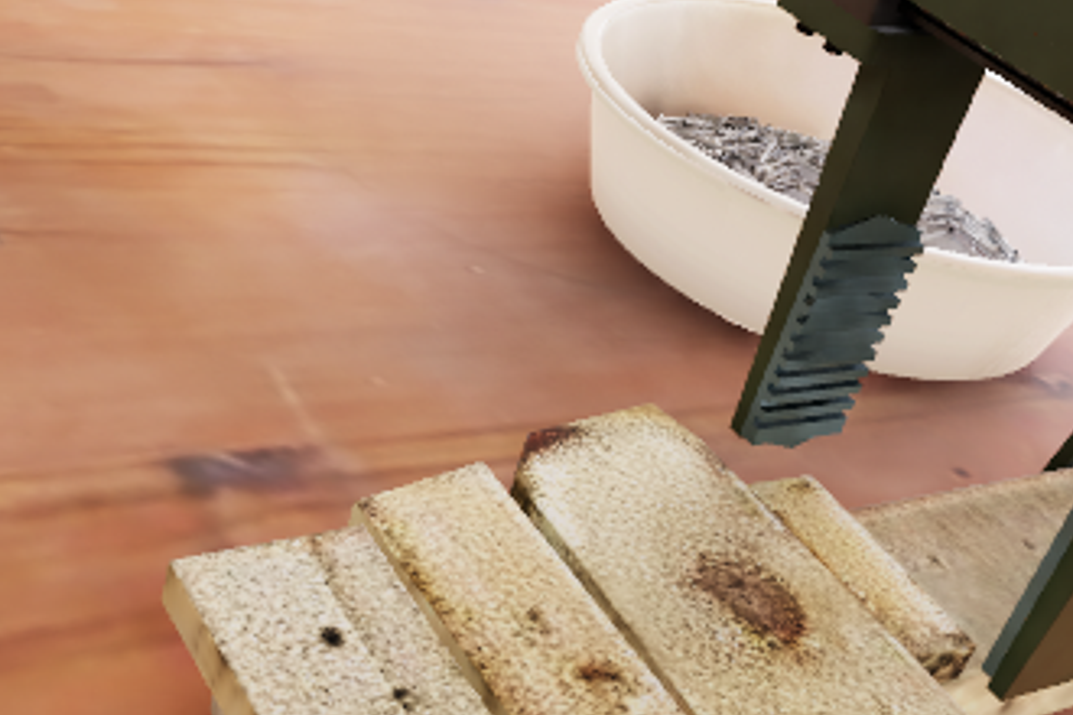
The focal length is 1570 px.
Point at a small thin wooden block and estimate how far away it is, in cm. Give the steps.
Position in the image: (944, 632)
Opposite edges: (778, 481), (962, 669)
Size in the image = √((962 − 778)² + (669 − 481)²) = 263 px
Real size ≈ 5.0 cm
Distance = focal length × real size / size in the image = 1570 × 5.0 / 263 = 29.8 cm
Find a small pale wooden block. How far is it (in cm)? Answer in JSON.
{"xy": [330, 697], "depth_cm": 22.7}
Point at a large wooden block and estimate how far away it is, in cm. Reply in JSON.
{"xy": [772, 612], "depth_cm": 27.1}
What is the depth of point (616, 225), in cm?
44.0
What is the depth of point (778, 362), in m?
0.299
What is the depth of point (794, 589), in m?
0.278
